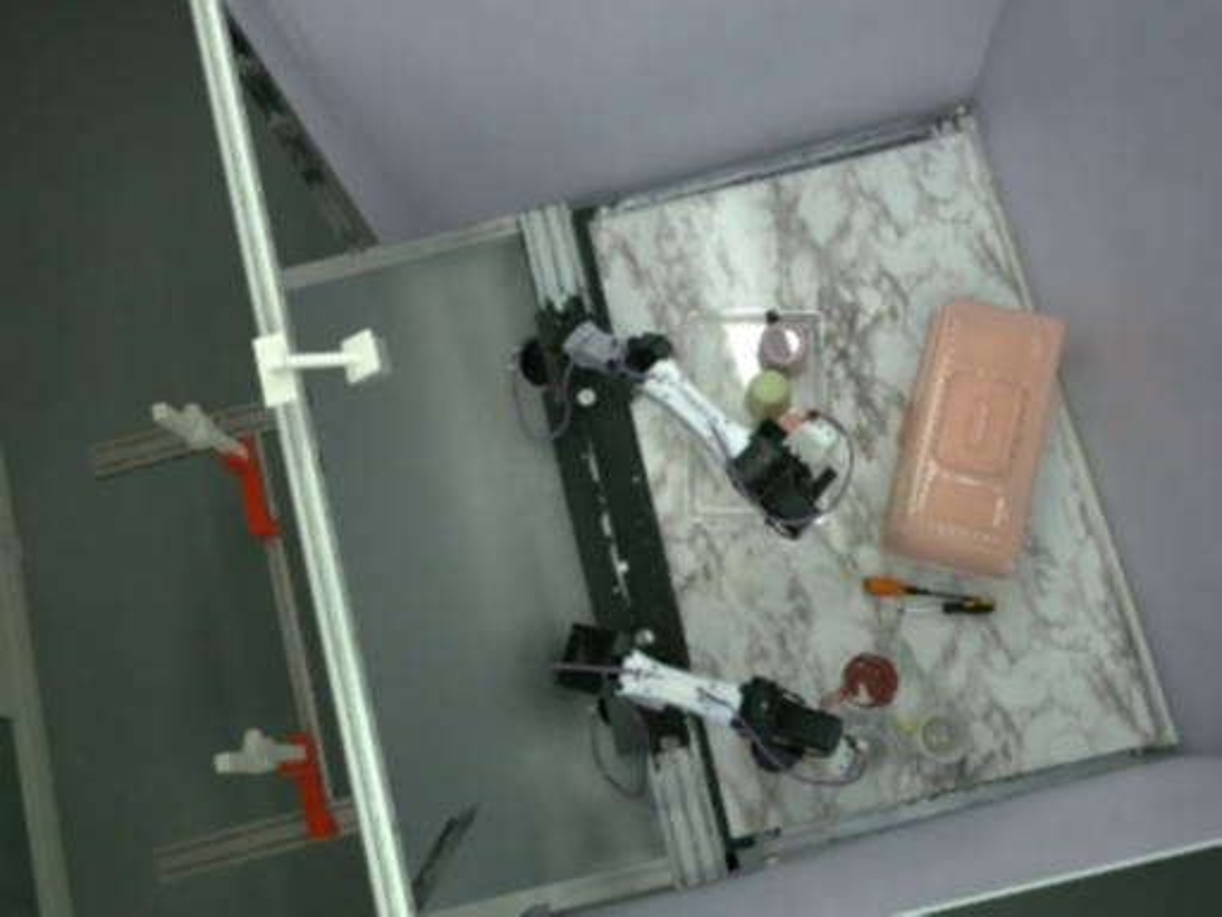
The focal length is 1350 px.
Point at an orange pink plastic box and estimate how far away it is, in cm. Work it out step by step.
Pixel: (996, 361)
Opposite edges: (942, 570), (997, 304)
Apparent span = √((997 − 942)² + (570 − 304)²) = 272 px
Actual span ≈ 43.0 cm
Depth = focal length × actual span ÷ apparent span = 1350 × 43.0 ÷ 272 = 213.4 cm
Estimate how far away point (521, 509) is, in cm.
234.7
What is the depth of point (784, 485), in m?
1.953
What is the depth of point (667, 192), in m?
2.476
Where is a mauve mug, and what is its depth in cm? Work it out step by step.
Pixel: (793, 352)
Opposite edges: (759, 340), (808, 353)
Apparent span = √((808 − 759)² + (353 − 340)²) = 51 px
Actual span ≈ 8.6 cm
Depth = focal length × actual span ÷ apparent span = 1350 × 8.6 ÷ 51 = 227.6 cm
